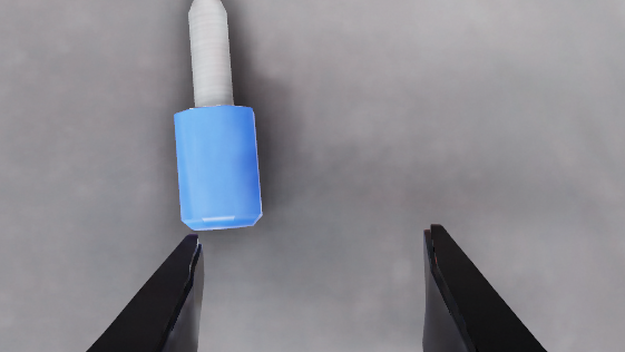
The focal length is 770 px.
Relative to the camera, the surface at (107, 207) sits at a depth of 17.2 centimeters.
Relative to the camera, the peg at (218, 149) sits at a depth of 15.4 centimeters.
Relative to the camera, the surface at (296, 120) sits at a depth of 17.1 centimeters.
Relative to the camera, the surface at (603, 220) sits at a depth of 17.4 centimeters.
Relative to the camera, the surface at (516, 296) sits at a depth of 17.5 centimeters.
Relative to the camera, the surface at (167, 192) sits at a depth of 17.2 centimeters.
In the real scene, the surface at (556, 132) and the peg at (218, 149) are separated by 7.6 centimeters, point to point.
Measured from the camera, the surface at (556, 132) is 17.3 centimeters away.
